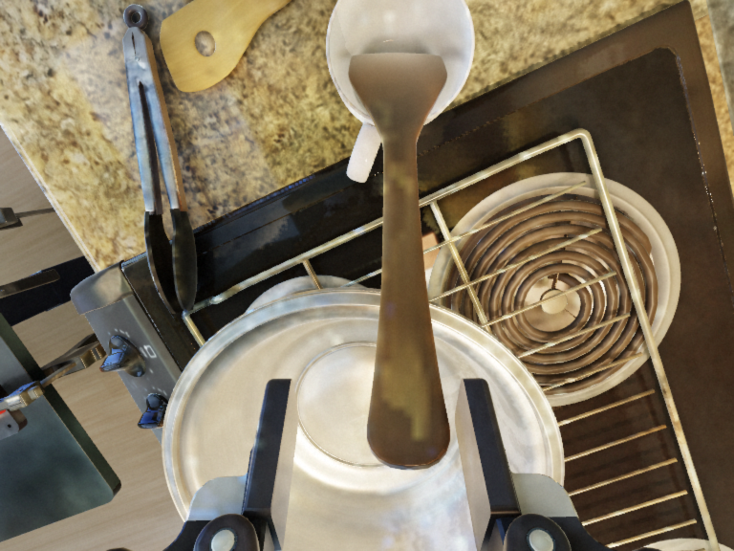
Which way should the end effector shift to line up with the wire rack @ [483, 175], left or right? right
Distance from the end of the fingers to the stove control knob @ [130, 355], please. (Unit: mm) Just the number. 405
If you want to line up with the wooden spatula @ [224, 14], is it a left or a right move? left
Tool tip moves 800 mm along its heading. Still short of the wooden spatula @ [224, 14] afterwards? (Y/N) N.
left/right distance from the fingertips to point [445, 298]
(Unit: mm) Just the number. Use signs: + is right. +75
